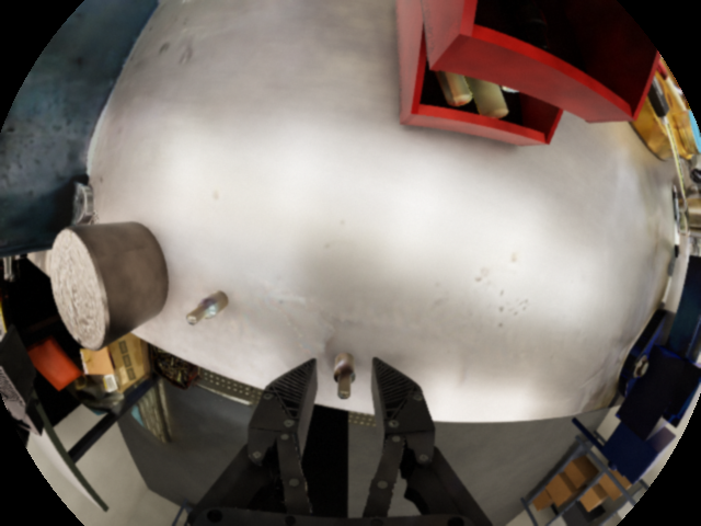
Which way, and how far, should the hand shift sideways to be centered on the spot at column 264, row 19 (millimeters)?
left: 68 millimeters
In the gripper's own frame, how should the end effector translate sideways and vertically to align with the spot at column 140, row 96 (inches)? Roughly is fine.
left: 8 inches; up: 9 inches
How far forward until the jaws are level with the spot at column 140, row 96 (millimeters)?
15 millimeters
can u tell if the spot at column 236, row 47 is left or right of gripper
left
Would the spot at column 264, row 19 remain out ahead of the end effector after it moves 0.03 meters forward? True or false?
false
